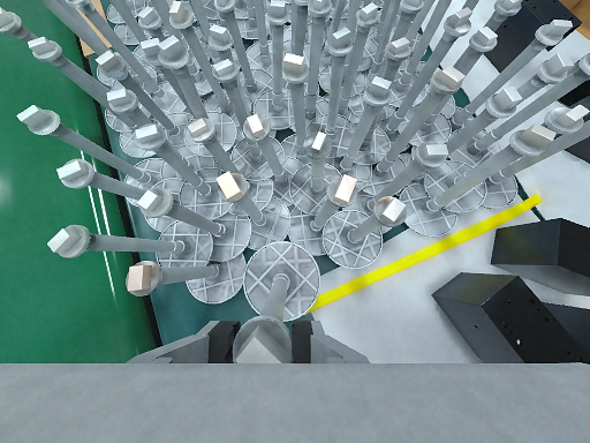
**Ranking the gray stand seen at (282, 269) and the surface at (164, 329) by distance from the camera, which comes out farther?
A. the gray stand seen at (282, 269) B. the surface at (164, 329)**
B

**Say the depth of the surface at (240, 305).
A. 41.8cm B. 27.4cm**
B

**Looking at this photo, what's the depth of the surface at (141, 177)?
A. 20.2cm B. 28.9cm**
B

**How far does the surface at (141, 177) sit from the surface at (180, 200)?
A. 2.9cm B. 4.5cm C. 7.0cm D. 1.8cm**
C

**Depth of the surface at (459, 258) from the viewer?
A. 6.6cm B. 28.2cm C. 3.2cm D. 13.6cm**
B

**Would the surface at (328, 128) be more than 70cm from the camera in this shot?
A. Yes B. No**
B

**Could you estimate how far the surface at (180, 200) is from the camera?
A. 76.4cm B. 18.5cm C. 47.6cm D. 29.7cm**
D

**Is the surface at (408, 267) out past 20cm from the camera?
A. No B. Yes**
B

